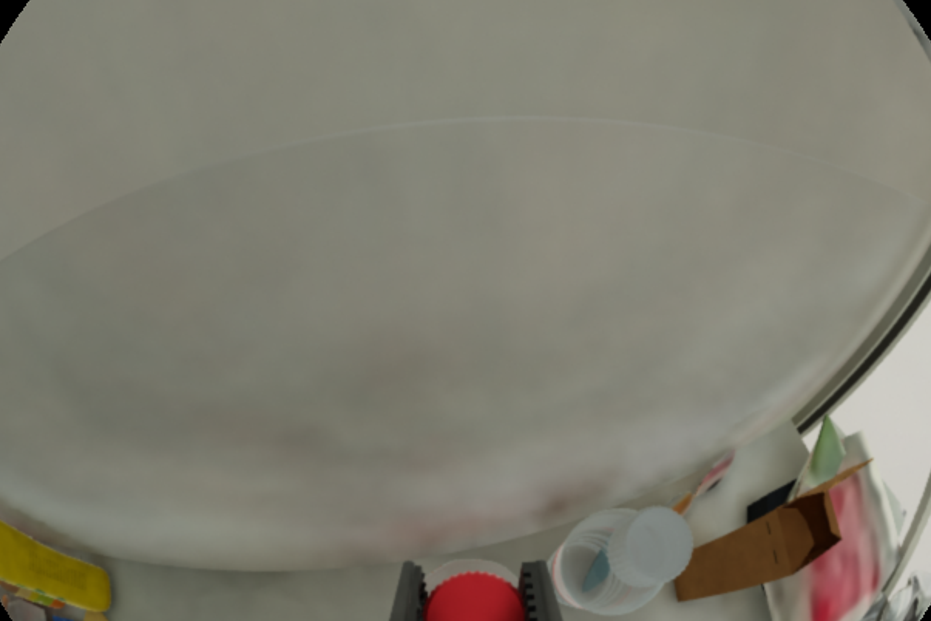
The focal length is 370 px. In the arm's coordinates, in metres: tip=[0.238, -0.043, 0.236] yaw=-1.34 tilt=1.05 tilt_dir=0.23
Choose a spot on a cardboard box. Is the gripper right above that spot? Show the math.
Cardboard box: pixel (707, 566)
Going straight down, the gripper lands at: (469, 597)
Offset right in the picture ≈ 0.194 m
Offset up in the picture ≈ -0.002 m
Picture right, in the arm's axes = (cos(yaw), sin(yaw)) = (cos(-1.34), sin(-1.34)) = (0.229, -0.973)
Picture up, in the arm's axes = (-sin(yaw), cos(yaw)) = (0.973, 0.229)
Move = offset right * picture right + offset up * picture up = 0.194 * (0.229, -0.973) + (-0.002) * (0.973, 0.229) = (0.042, -0.189) m
New position = tip + move = (0.238, -0.043) + (0.042, -0.189) = (0.280, -0.232) m
Length of the move = sqrt(0.042^2 + (-0.189)^2) = 0.194 m
Lined up (within 0.02 m)? 0.194 >= 0.02, so no
